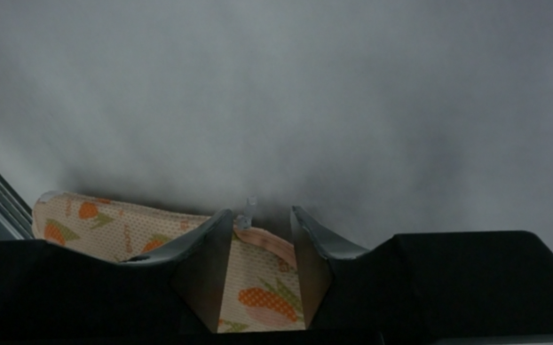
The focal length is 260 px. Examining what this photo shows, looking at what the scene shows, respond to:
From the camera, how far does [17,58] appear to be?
206mm

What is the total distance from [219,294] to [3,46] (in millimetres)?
253

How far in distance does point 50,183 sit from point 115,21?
0.210 meters

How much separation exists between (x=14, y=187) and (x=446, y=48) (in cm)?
43.7

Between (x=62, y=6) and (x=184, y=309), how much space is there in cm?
19.9

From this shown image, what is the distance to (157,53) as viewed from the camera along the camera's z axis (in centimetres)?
15.6

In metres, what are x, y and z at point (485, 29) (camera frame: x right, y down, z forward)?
(0.077, -0.052, 0.098)

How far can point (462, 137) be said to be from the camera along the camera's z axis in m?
0.115

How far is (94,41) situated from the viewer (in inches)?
6.68

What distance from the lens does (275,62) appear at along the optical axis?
132 millimetres

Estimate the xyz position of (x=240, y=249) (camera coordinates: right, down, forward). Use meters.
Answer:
(-0.022, 0.047, 0.155)

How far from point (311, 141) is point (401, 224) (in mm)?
69

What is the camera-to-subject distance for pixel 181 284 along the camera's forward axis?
2.90 inches

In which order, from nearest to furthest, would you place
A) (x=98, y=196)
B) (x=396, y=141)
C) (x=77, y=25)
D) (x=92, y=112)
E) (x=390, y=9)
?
(x=390, y=9) → (x=396, y=141) → (x=77, y=25) → (x=92, y=112) → (x=98, y=196)

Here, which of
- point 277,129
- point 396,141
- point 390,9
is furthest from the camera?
point 277,129

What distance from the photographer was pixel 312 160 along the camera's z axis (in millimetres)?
148

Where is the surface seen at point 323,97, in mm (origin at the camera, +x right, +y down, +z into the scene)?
(23, -37, 130)

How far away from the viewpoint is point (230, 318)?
166mm

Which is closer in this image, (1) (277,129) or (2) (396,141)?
(2) (396,141)

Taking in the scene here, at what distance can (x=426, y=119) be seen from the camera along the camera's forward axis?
0.385ft

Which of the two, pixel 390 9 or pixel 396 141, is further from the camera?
pixel 396 141

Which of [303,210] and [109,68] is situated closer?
[303,210]

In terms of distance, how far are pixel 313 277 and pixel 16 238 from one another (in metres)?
0.495
